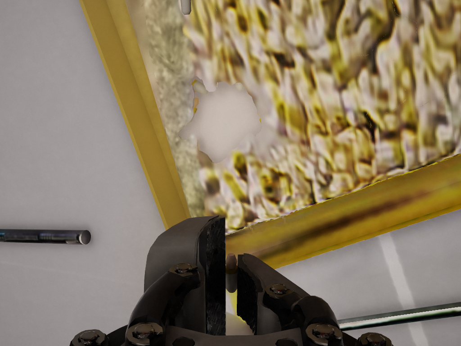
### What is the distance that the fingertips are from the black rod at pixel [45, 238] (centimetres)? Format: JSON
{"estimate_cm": 18.7}

